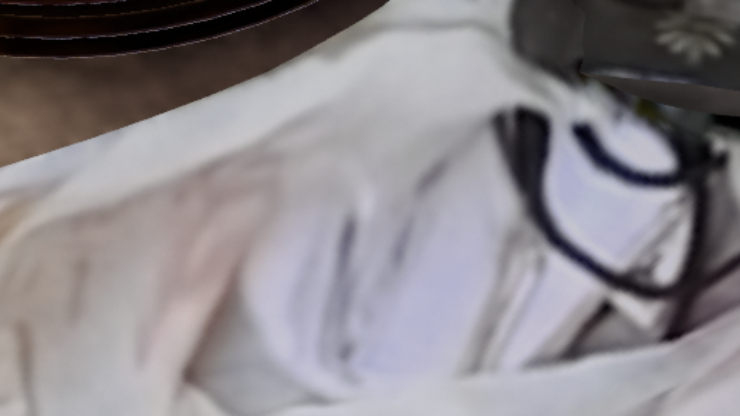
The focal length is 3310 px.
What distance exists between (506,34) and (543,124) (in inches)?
0.69

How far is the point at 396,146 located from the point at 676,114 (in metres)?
0.053

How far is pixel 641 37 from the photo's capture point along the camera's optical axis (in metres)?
0.607

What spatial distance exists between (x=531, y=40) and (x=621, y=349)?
0.059 metres

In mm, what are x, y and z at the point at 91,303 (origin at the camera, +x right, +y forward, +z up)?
(-49, 586, -17)

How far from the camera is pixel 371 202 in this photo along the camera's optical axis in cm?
59.7

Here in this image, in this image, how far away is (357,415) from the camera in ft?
1.936

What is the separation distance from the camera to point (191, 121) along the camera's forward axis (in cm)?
59.8

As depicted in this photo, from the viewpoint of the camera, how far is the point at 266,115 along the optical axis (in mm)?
598

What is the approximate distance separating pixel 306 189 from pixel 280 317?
0.078ft

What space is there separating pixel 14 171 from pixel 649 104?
11.7 cm

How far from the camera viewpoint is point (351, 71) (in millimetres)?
599

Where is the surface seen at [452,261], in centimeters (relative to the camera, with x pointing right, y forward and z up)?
(1.5, 59.9, -1.0)

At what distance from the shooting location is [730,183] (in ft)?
1.982

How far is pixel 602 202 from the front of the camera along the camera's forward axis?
1.982ft

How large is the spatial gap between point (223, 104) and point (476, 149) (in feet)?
0.152

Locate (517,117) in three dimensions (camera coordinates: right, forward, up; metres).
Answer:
(0.027, 0.600, 0.016)

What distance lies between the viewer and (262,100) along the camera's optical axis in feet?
1.963
